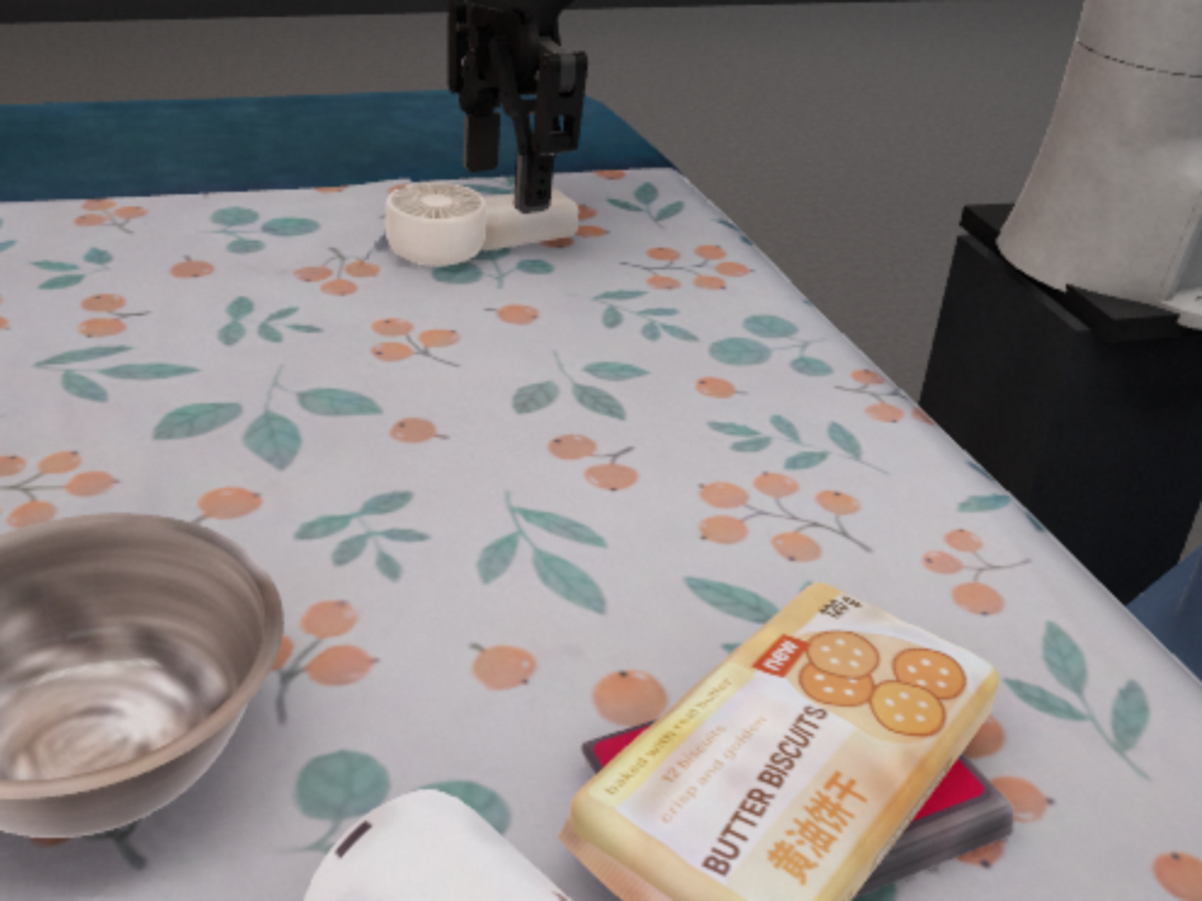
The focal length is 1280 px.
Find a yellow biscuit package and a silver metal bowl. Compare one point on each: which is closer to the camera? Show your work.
Yellow biscuit package: pixel (887, 717), depth ~ 42.0 cm
Silver metal bowl: pixel (151, 610), depth ~ 47.2 cm
Compare the depths: 42.0 < 47.2
Answer: yellow biscuit package
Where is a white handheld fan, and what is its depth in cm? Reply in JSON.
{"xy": [457, 224], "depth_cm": 76.5}
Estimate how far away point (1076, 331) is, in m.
0.766
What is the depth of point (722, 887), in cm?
36.0
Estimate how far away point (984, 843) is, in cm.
42.2
